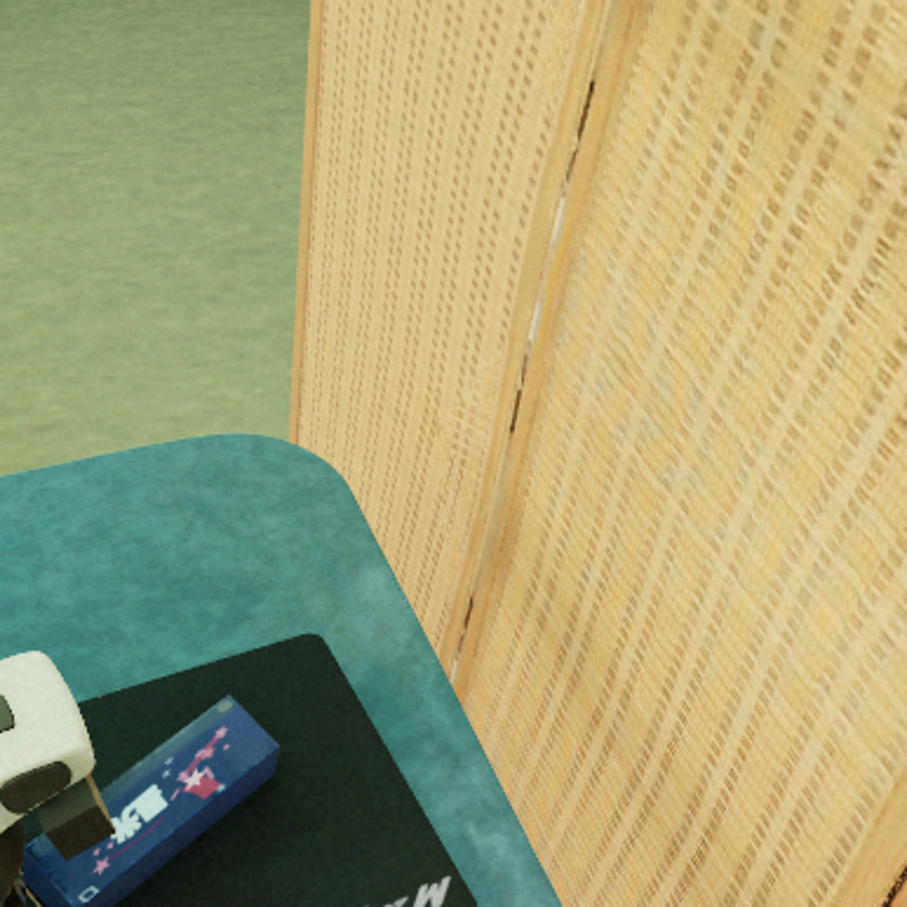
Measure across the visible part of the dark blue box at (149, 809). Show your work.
Actual span ≈ 16.9 cm
Endpoints: (41, 899), (256, 723)
Span in pixels = √((256 − 41)² + (899 − 723)²) = 278 px
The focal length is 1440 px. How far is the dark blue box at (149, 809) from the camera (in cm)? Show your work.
Depth = focal length × actual span / span in pixels = 1440 × 16.9 / 278 = 87.5 cm
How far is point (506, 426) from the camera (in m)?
1.126
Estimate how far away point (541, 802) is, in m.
1.186
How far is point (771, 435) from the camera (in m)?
0.788
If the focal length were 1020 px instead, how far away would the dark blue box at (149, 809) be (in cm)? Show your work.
Depth = focal length × actual span / span in pixels = 1020 × 16.9 / 278 = 62.0 cm
